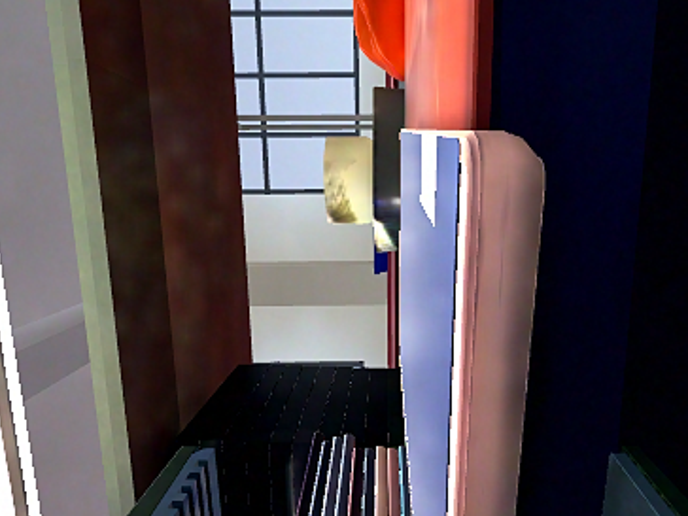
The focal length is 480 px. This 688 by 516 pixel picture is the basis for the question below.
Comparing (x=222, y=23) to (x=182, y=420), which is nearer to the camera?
(x=182, y=420)

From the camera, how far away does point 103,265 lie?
620 millimetres

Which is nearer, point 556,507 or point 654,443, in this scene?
point 556,507

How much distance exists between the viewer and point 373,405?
74.1 centimetres

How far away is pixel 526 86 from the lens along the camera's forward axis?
0.139 metres

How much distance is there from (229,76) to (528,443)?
3.701ft

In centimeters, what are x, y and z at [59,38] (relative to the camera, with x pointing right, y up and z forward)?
(-32.7, 25.4, 60.2)

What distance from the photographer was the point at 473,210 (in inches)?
2.67

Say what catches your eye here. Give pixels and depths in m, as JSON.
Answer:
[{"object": "dark slab", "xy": [282, 441], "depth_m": 0.646}, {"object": "long rail", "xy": [103, 103], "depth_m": 0.618}]

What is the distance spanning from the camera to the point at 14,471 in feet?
2.415

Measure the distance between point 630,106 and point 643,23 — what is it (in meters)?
0.023

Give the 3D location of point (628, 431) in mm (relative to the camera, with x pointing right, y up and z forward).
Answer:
(828, -505, 1290)

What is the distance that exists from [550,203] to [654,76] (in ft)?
4.441

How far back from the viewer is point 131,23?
701 millimetres

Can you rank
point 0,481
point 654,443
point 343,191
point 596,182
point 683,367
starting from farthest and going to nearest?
point 654,443 → point 683,367 → point 0,481 → point 343,191 → point 596,182

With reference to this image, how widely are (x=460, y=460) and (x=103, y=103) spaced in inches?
25.95

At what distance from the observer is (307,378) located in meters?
0.862

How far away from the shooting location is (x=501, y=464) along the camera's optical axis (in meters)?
0.078
